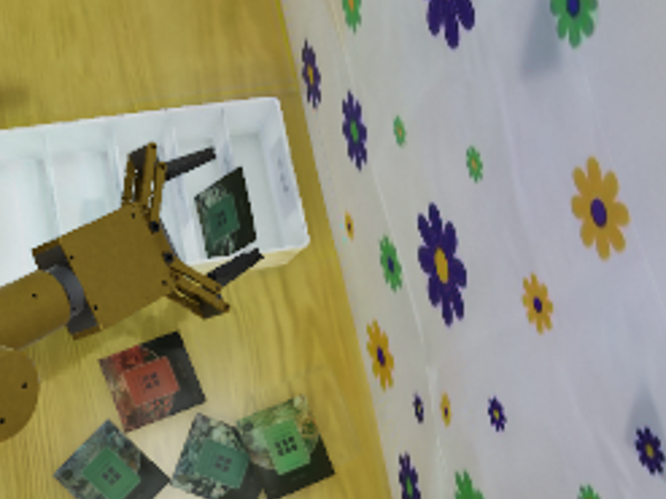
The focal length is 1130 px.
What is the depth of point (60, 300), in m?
0.87
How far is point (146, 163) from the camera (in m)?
0.97
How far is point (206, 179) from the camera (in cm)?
119.4
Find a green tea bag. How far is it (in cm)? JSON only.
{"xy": [268, 435], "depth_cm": 113.5}
